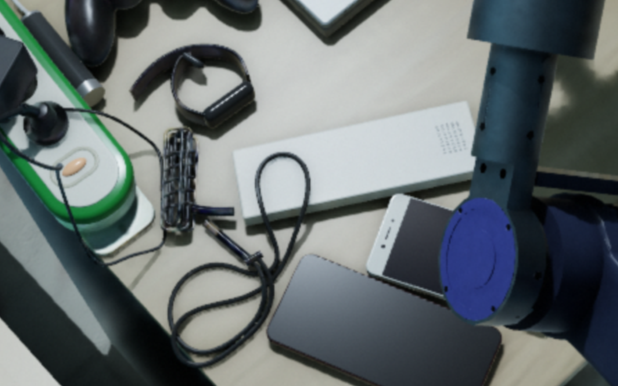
The image puts the long white box at (401, 139) at a depth of one hundred sixteen centimetres.
From the lens, point (309, 31) is about one hundred twenty-two centimetres away.
Of point (92, 129) and point (74, 343), the one with the larger depth is point (74, 343).
In this image, the depth of the black smartphone at (416, 345) is roughly one hundred nine centimetres.
Point (36, 216) has a depth from the camera of one hundred forty-eight centimetres.
The distance from the camera to point (302, 108) is one hundred nineteen centimetres.
Point (380, 338) lies at roughly one hundred ten centimetres from the camera.
